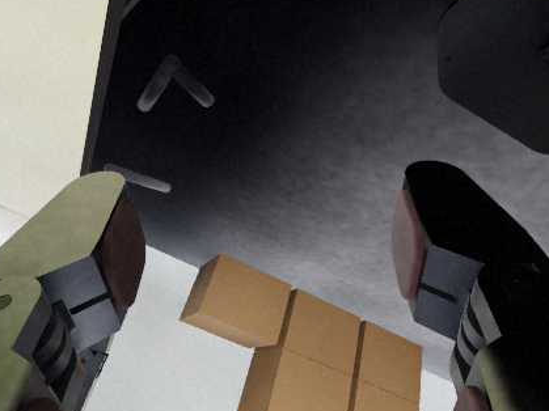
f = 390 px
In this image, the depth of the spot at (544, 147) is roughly 33 inches.
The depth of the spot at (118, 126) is 66 inches.
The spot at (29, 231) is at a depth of 5 inches.
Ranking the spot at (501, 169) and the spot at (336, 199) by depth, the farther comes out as the spot at (336, 199).
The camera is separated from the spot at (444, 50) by 28 inches.
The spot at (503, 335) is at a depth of 3 inches.
